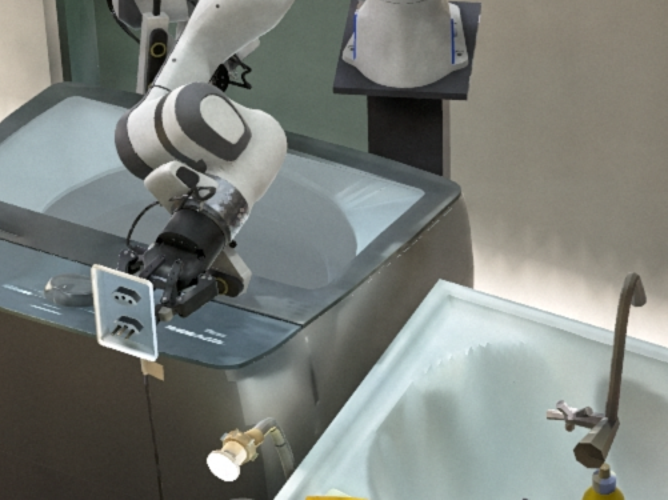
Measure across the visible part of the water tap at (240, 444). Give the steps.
True span ≈ 8.1 cm
Opposite edges: (213, 472), (257, 428)
Span in the image = √((257 − 213)² + (472 − 428)²) = 62 px
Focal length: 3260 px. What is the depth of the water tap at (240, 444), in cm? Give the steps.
Distance from the camera = focal length × true span ÷ span in the image = 3260 × 8.1 ÷ 62 = 425.9 cm
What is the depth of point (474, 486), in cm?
441.2
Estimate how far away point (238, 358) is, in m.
4.17
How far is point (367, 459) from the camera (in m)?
4.21
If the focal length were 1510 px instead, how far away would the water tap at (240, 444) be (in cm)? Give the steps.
Distance from the camera = focal length × true span ÷ span in the image = 1510 × 8.1 ÷ 62 = 197.3 cm
